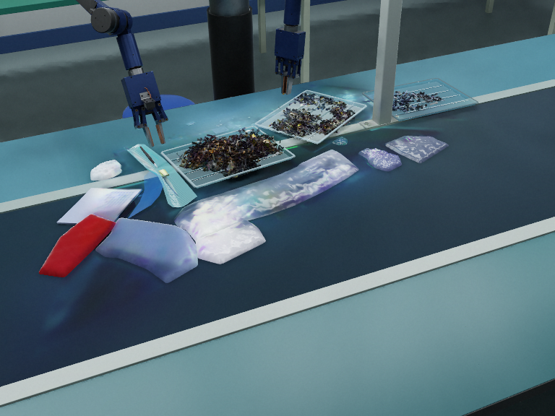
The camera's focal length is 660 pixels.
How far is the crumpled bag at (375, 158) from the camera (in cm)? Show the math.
Physical size ~ 13.0 cm
Edge pixels: (358, 152), (399, 166)
Apparent size = sqrt((399 - 358)**2 + (166 - 152)**2) = 43 px
Depth = focal length * physical size / apparent size = 660 * 13.0 / 43 = 199.5 cm
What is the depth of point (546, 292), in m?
1.437
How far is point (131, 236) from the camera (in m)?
1.606
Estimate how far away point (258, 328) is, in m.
1.361
